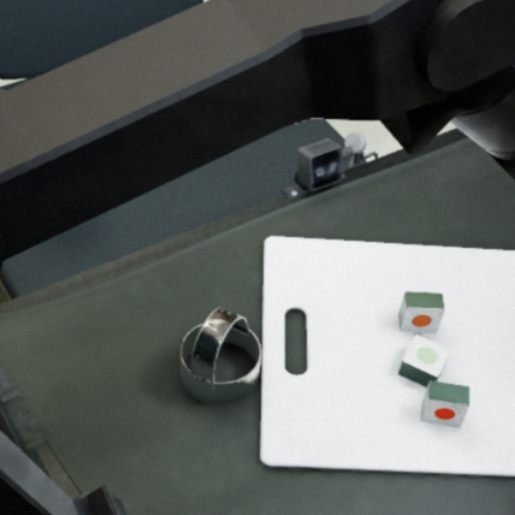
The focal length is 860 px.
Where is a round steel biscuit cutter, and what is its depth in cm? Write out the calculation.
Location: (209, 337)
Endpoints: (220, 307), (220, 403)
Apparent size = 403 - 307 = 96 px
Actual size ~ 8.9 cm
Distance = focal length * actual size / apparent size = 860 * 8.9 / 96 = 79.7 cm
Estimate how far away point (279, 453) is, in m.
0.751
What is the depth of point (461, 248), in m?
0.921
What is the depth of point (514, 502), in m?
0.746
